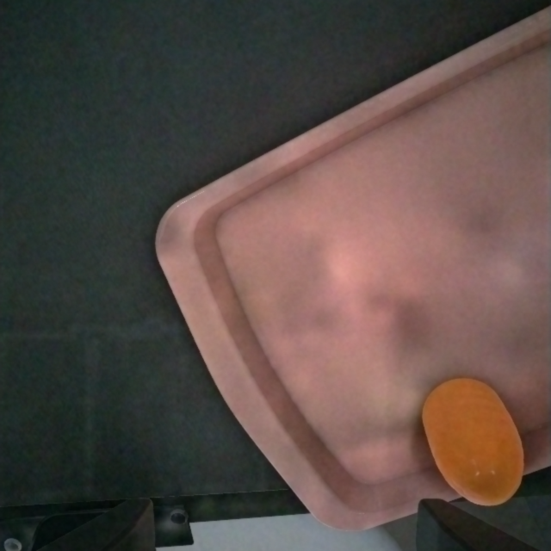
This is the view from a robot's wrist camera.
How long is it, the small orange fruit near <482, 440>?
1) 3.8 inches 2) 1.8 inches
2)
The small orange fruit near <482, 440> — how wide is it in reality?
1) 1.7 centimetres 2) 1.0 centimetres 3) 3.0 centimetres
3)
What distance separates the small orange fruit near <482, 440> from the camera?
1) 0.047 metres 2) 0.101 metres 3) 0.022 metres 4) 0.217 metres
4)
